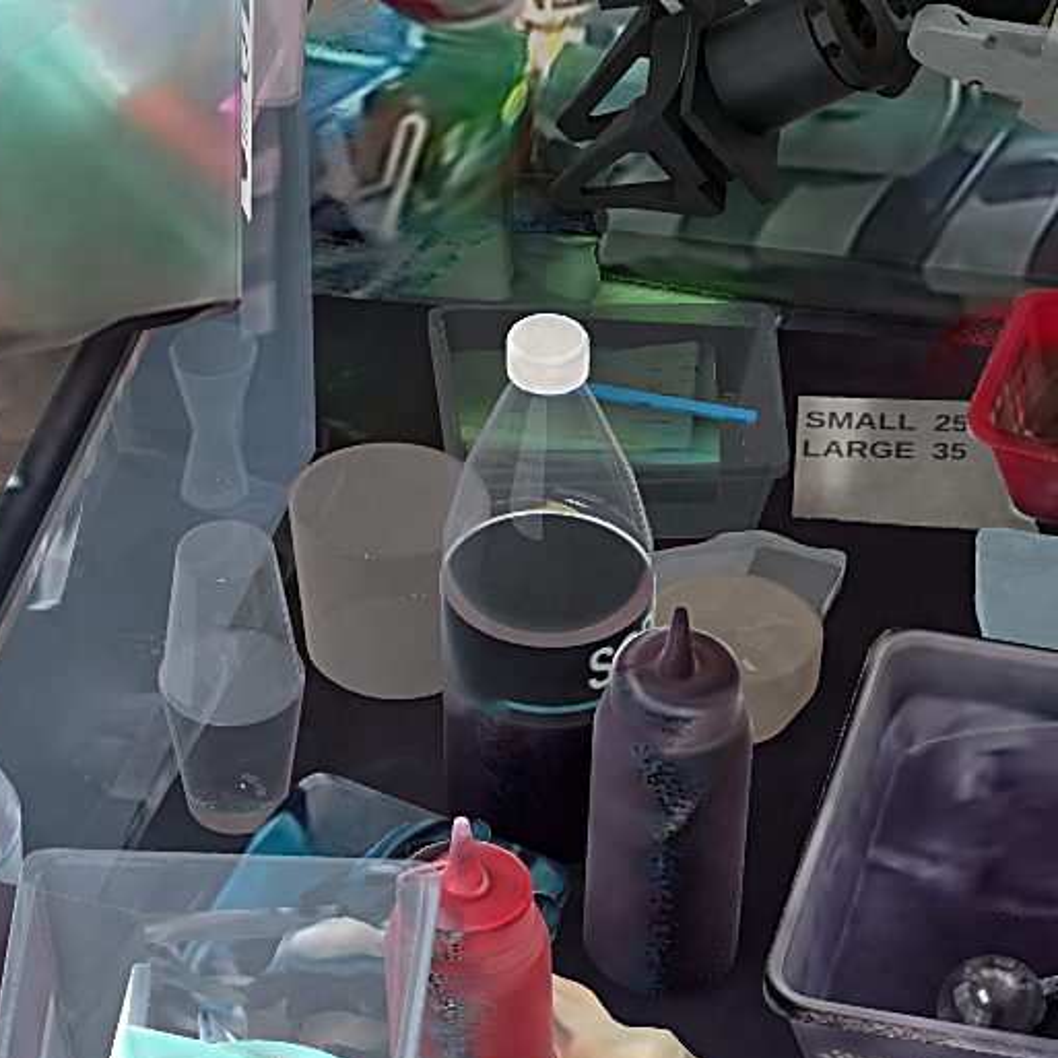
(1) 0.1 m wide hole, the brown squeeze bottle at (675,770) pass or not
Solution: yep
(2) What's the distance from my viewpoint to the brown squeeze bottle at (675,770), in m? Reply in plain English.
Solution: The brown squeeze bottle at (675,770) sits about 2.04 m away.
